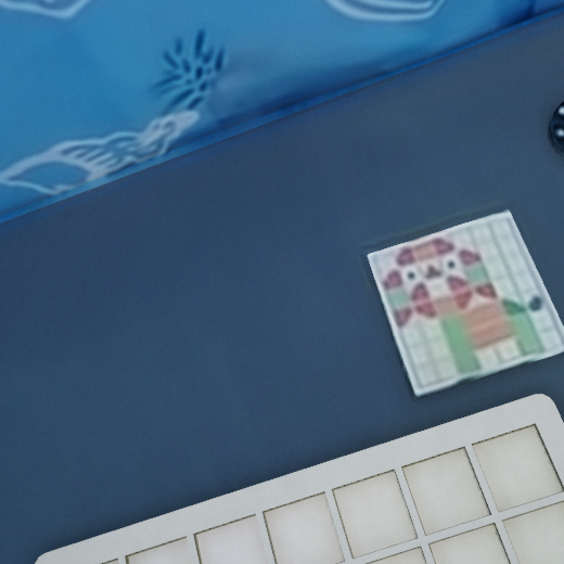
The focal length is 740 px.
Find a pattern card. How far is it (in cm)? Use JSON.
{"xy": [495, 293], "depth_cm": 31.8}
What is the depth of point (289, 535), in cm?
29.1
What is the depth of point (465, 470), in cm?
28.9
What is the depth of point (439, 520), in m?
0.283
